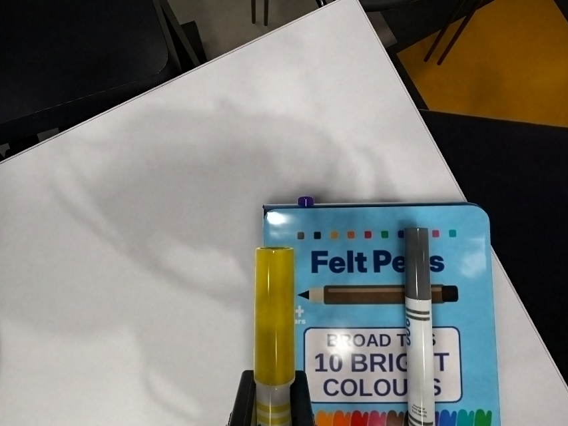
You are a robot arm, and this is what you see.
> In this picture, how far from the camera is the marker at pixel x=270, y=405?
about 8 centimeters
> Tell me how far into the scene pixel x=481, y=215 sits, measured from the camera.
about 17 centimeters
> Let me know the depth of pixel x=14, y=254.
about 20 centimeters
